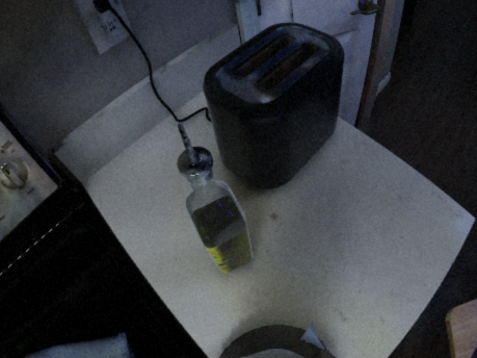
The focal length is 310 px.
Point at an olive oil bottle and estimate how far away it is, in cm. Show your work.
Pixel: (202, 203)
Opposite edges: (198, 234), (243, 211)
Size in pixels = sqrt((243 - 198)^2 + (234 - 211)^2) = 51 px
True size: about 5.4 cm
Depth = focal length * true size / size in pixels = 310 * 5.4 / 51 = 32.8 cm
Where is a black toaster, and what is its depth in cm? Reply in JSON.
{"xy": [260, 109], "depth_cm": 38.1}
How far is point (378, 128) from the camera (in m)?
1.587
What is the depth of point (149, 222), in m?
0.545
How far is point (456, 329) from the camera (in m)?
0.377
